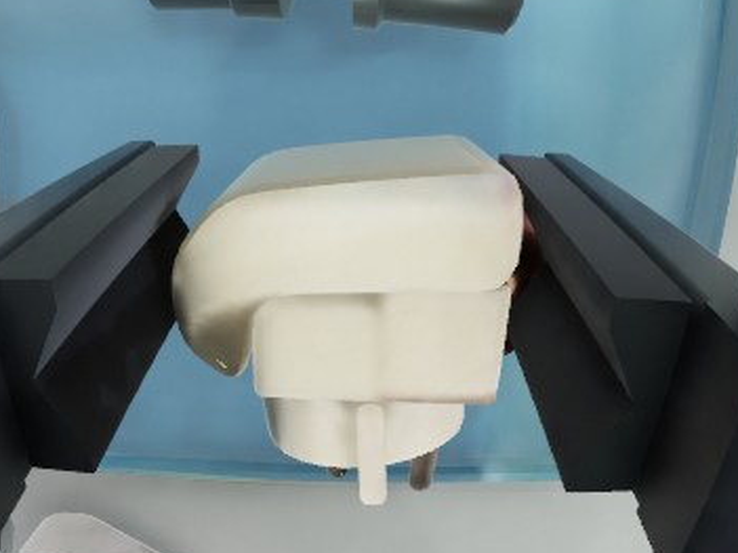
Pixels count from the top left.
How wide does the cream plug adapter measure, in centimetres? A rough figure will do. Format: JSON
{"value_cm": 5}
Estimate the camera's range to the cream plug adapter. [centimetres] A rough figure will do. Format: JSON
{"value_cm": 8}
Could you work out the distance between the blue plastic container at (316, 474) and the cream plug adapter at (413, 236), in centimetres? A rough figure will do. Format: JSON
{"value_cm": 10}
